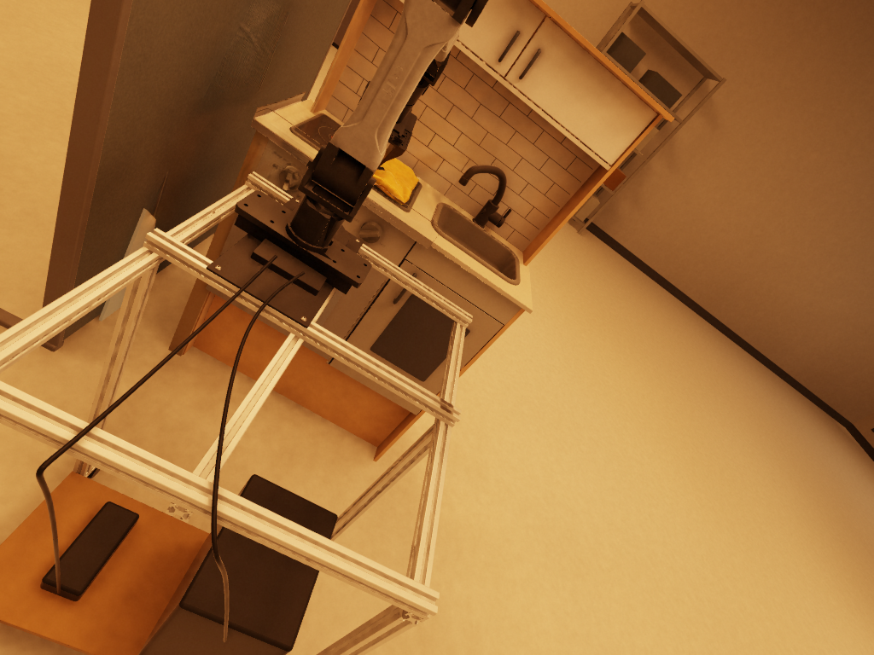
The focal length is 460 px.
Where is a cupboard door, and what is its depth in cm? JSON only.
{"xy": [604, 128], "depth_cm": 95.3}
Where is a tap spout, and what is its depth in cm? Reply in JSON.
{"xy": [498, 172], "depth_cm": 102.2}
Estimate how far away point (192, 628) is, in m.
0.60
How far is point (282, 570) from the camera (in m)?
0.66
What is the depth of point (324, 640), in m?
0.95
